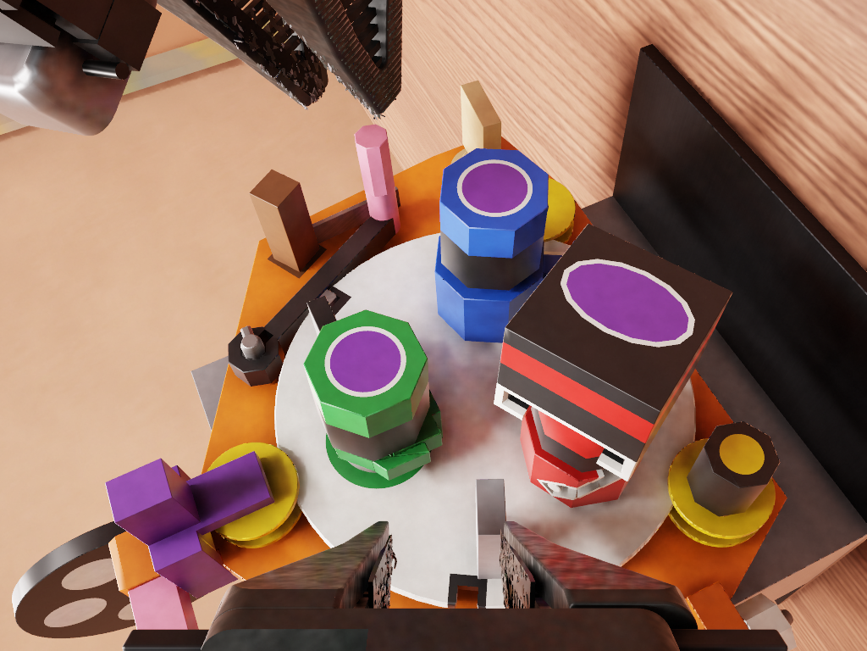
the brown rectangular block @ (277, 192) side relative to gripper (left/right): left
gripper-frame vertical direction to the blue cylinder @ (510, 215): up
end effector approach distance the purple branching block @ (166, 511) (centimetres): 4.1
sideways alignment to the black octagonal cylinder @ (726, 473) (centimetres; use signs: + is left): -8.4
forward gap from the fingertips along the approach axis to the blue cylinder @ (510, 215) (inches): 2.8
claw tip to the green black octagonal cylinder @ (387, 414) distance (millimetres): 45
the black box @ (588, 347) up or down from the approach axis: up
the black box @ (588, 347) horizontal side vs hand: right
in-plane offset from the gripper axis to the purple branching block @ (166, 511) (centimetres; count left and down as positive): 8.4, 1.3
